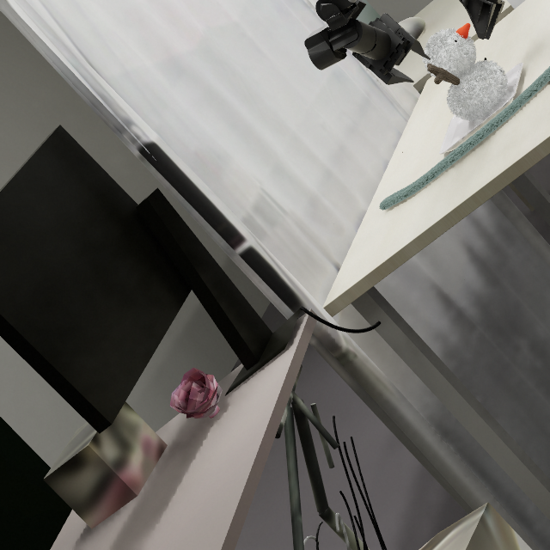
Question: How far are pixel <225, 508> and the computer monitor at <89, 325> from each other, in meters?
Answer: 0.48 m

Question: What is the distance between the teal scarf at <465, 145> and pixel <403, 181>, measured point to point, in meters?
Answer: 0.28 m

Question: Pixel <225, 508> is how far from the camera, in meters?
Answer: 2.49 m

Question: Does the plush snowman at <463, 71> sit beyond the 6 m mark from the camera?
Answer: no

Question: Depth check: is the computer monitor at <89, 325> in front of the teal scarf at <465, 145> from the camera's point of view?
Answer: yes

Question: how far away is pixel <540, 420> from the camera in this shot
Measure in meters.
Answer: 3.74 m

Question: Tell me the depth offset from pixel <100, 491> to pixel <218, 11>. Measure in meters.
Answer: 0.75 m

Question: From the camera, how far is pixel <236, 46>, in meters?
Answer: 3.71 m

